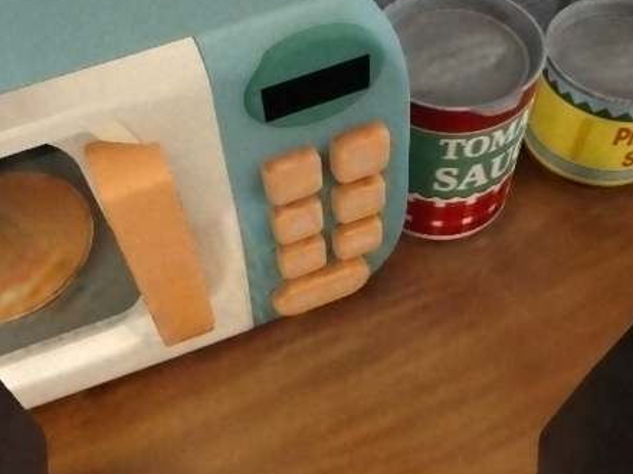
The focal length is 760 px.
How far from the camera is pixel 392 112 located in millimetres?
227

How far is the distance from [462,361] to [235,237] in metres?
0.11

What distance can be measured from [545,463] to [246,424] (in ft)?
0.69

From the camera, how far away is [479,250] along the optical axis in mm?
329

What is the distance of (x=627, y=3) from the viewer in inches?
13.14

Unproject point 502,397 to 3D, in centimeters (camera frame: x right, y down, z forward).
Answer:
(7.1, 6.1, 29.1)

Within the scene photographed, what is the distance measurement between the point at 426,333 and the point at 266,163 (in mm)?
120

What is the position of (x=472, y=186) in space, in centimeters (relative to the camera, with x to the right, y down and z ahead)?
(6.2, -2.0, 30.2)

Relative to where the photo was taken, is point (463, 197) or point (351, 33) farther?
point (463, 197)

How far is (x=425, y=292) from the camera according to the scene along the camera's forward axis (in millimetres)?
318

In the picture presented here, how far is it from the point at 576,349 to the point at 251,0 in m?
0.19

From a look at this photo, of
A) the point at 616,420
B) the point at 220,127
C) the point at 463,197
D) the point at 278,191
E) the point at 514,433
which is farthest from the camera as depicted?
the point at 463,197

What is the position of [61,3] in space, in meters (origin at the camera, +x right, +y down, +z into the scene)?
(-0.069, -0.063, 0.203)

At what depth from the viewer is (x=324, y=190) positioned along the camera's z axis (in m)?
0.24

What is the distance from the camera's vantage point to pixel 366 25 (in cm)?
19.8

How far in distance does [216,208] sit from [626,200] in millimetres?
202

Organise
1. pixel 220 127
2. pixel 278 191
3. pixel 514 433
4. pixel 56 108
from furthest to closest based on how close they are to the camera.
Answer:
pixel 514 433, pixel 278 191, pixel 220 127, pixel 56 108

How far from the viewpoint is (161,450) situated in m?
0.28

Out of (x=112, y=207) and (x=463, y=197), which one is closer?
(x=112, y=207)

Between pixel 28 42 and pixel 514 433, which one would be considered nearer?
pixel 28 42

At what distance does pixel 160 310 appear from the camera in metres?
0.24

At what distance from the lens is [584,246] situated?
0.33 m

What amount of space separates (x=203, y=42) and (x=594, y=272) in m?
0.20
